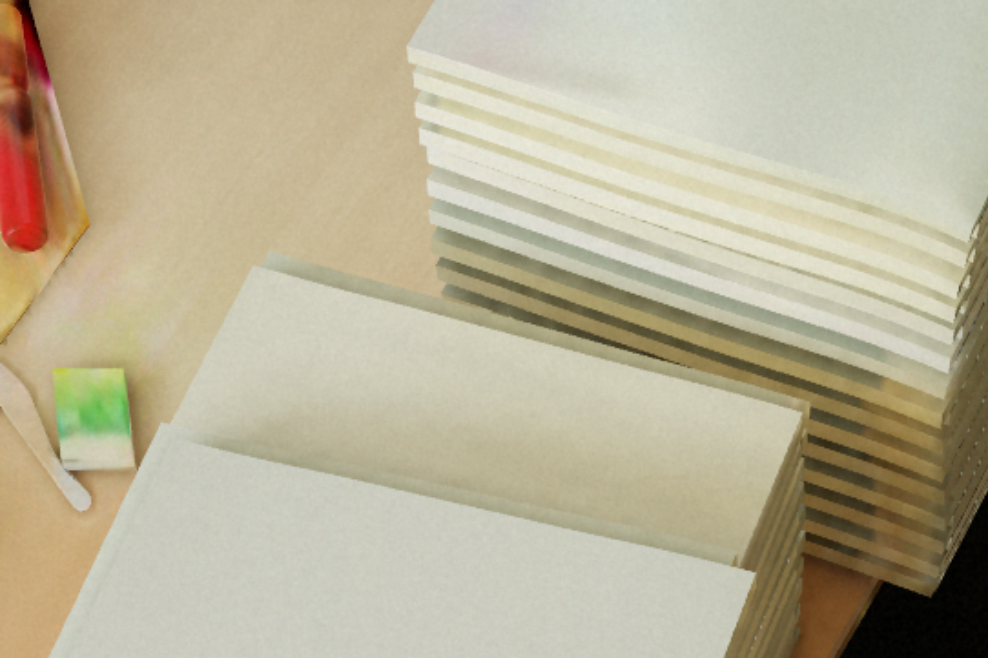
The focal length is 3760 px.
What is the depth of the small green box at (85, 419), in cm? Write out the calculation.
Real size: about 5.2 cm
Edge pixels: (58, 422), (129, 415)
Size in pixels = sqrt((129 - 58)^2 + (422 - 415)^2) = 71 px
Depth = focal length * real size / size in pixels = 3760 * 5.2 / 71 = 275.4 cm
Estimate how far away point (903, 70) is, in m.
2.33
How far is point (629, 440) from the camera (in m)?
2.37
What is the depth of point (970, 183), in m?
2.29
